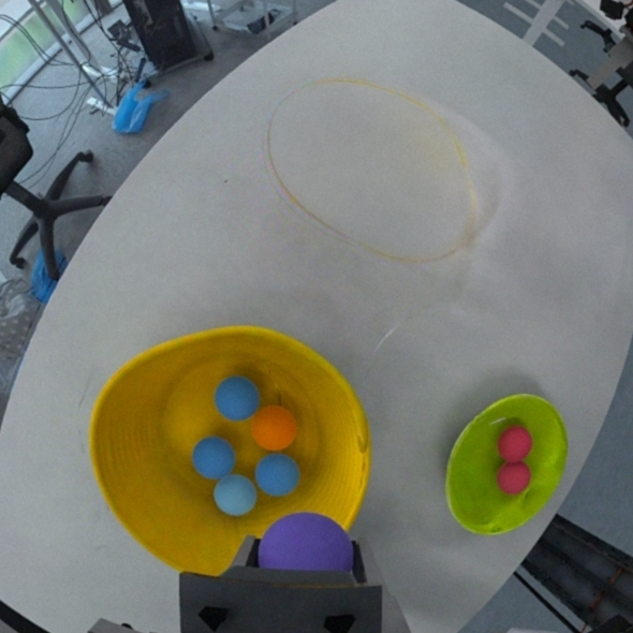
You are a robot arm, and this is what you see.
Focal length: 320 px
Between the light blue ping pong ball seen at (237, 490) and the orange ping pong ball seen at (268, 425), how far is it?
They're about 2.7 inches apart.

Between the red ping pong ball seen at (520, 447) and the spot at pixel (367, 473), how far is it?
They're about 7.3 inches apart.

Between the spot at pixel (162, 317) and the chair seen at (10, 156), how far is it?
They're about 40.1 inches apart.

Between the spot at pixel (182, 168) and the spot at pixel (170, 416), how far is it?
They're about 10.7 inches apart.

